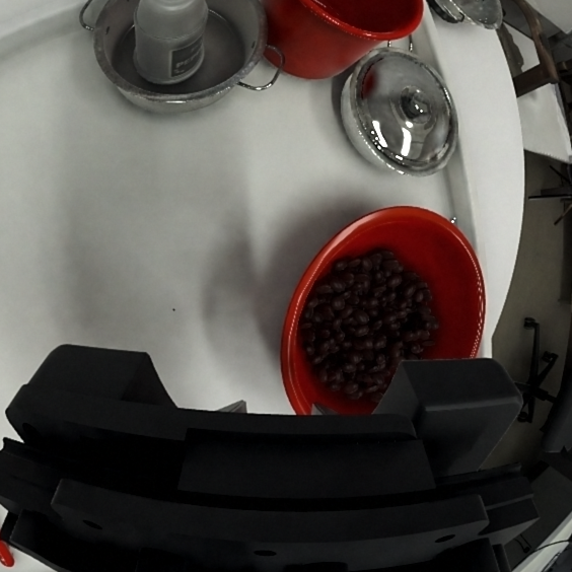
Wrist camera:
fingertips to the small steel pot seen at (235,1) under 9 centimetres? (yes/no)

no

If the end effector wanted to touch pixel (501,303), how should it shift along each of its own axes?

23.7 centimetres to the right, then 5.2 centimetres down, then 16.8 centimetres forward

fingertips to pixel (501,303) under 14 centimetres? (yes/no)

no

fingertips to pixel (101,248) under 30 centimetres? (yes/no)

yes

